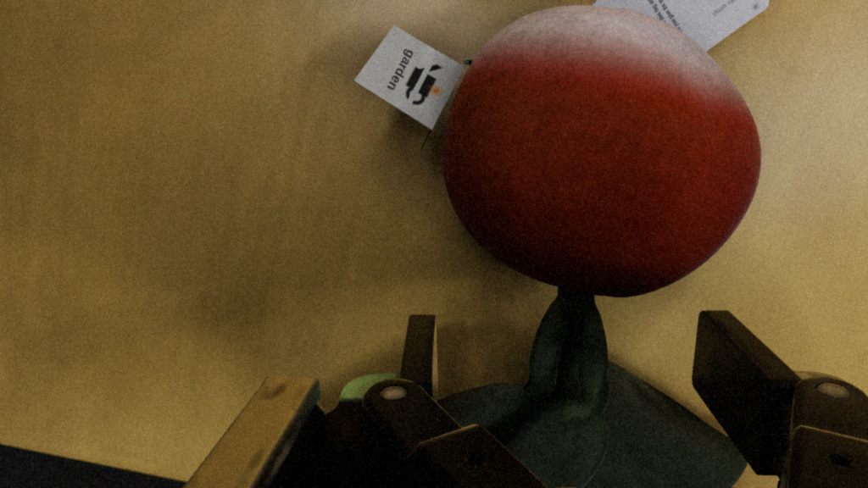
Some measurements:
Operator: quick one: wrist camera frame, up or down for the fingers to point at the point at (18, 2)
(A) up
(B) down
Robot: A
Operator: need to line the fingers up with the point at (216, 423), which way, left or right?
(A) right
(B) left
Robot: B
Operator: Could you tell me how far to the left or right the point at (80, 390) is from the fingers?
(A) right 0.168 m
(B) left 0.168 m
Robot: B
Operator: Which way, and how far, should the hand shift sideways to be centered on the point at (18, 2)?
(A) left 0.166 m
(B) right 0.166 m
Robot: A
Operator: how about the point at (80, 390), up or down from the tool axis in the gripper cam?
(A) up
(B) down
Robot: B
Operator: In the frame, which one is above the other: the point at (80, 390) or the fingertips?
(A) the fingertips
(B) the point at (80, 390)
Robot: A
